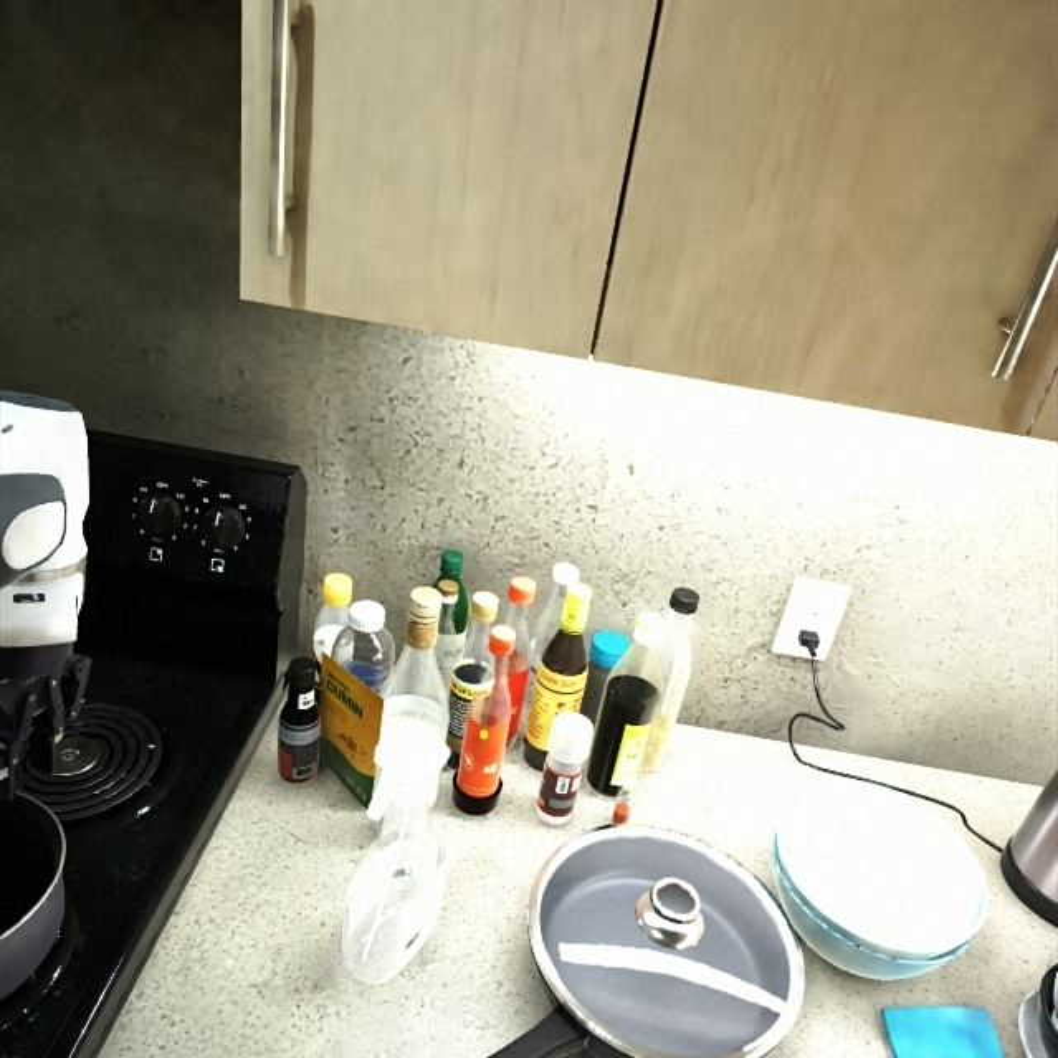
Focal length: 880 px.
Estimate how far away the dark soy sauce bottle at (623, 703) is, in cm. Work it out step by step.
Real size ~ 6.8 cm
Edges: (602, 698), (657, 712)
Size in pixels = sqrt((657 - 602)**2 + (712 - 698)**2) = 57 px
Distance = focal length * real size / size in pixels = 880 * 6.8 / 57 = 105.0 cm
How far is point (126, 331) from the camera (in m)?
1.07
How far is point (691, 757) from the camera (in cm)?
120.8
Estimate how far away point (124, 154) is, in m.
0.98
